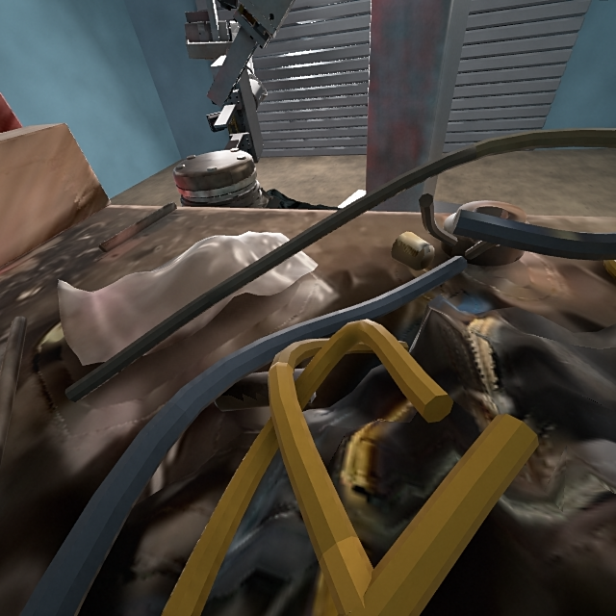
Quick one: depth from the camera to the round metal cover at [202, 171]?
39.8 centimeters.

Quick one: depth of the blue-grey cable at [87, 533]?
4.3 centimeters.

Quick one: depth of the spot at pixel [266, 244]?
14.5 centimeters.

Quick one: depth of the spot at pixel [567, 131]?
6.8 centimeters.

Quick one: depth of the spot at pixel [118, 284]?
12.6 centimeters.

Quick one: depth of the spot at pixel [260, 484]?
6.5 centimeters.

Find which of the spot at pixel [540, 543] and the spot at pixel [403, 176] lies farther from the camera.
The spot at pixel [403, 176].

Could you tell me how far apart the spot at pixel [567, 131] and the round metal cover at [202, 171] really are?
41.4 centimeters.

